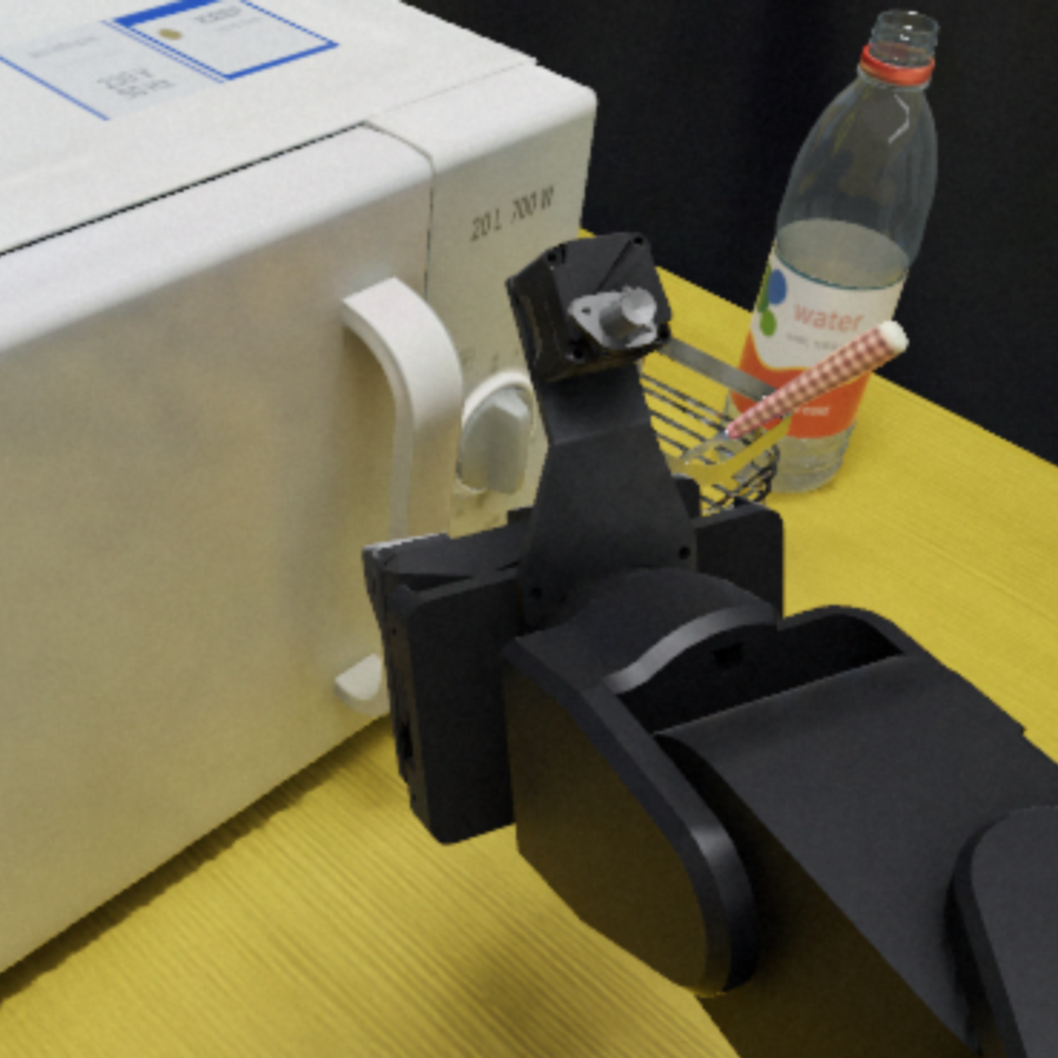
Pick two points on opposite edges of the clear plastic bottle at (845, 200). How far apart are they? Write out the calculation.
Physical size ≈ 6.1 cm
Endpoints: (788, 185), (925, 221)
Size in pixels = sqrt((925 - 788)^2 + (221 - 185)^2) = 142 px
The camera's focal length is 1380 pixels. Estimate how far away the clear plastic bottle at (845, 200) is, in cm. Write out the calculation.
Distance = focal length * physical size / size in pixels = 1380 * 6.1 / 142 = 59.3 cm
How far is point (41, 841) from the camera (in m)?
0.437
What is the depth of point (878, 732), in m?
0.249
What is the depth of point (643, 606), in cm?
29.1
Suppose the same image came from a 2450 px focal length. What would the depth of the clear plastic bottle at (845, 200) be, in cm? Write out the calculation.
Distance = focal length * physical size / size in pixels = 2450 * 6.1 / 142 = 105.2 cm
